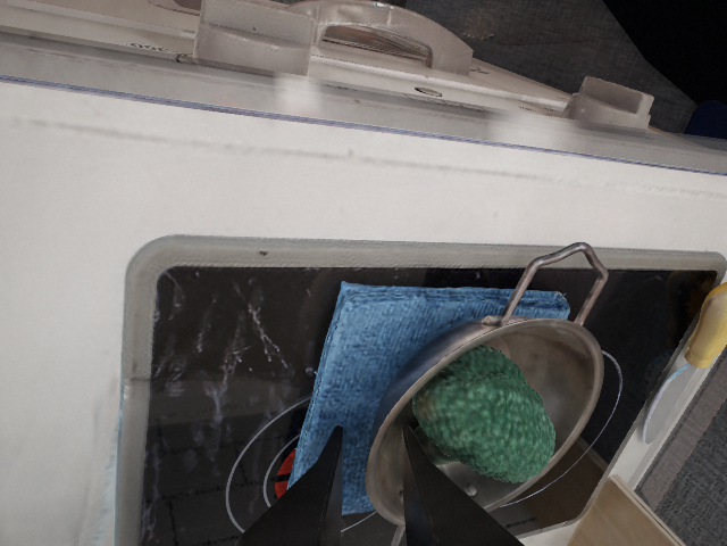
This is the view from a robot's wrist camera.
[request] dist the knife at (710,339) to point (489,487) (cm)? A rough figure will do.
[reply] Looks like 15 cm.
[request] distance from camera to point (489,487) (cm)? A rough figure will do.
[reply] Close to 23 cm.
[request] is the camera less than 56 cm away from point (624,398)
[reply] yes
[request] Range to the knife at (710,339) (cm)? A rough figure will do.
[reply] Its depth is about 29 cm.
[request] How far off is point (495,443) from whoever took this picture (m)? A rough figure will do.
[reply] Close to 0.18 m.
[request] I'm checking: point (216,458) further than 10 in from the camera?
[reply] no
